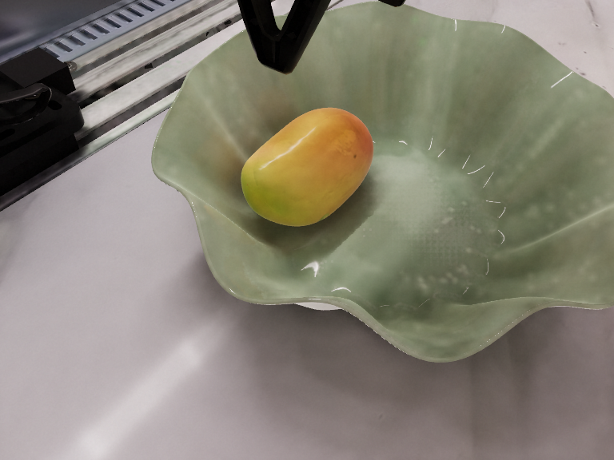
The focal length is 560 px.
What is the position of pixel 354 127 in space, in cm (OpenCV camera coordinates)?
(2.4, -5.3, 28.9)

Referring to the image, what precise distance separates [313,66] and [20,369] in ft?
0.73

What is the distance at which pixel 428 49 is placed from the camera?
0.34 metres

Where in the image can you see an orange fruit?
(287, 163)

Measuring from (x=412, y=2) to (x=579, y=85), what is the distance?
20.6 cm

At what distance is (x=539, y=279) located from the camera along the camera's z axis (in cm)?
25.5

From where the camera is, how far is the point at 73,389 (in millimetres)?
242

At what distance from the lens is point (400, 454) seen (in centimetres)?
23.0

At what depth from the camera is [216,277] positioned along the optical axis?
210 mm

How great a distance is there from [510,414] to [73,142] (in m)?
0.28

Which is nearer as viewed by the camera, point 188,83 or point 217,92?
point 188,83

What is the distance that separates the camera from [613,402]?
0.25m

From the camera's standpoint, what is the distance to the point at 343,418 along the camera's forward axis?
23.9cm

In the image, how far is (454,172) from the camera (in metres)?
0.33

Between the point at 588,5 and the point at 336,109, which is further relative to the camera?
the point at 588,5

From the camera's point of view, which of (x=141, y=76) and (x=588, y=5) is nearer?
(x=141, y=76)

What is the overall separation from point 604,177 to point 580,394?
0.10 m

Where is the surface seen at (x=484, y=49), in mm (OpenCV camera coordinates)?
(100, -102, 320)
